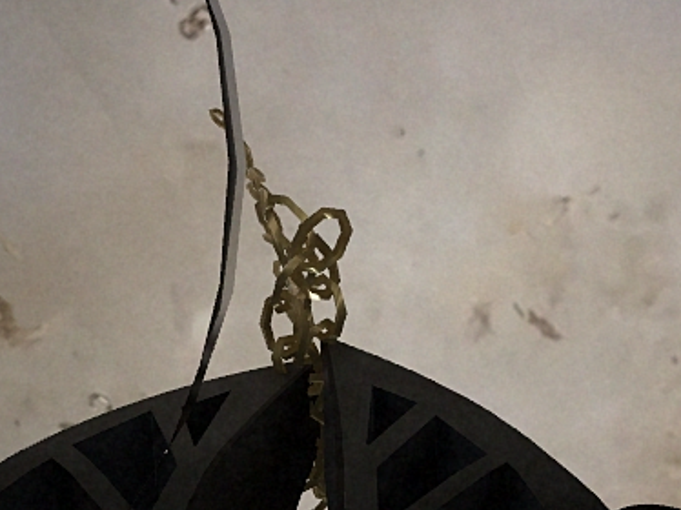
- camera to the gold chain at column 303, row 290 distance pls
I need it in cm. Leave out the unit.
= 13.2
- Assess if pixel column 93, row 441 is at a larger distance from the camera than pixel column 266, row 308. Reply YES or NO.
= NO
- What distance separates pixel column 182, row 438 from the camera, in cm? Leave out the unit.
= 10.9
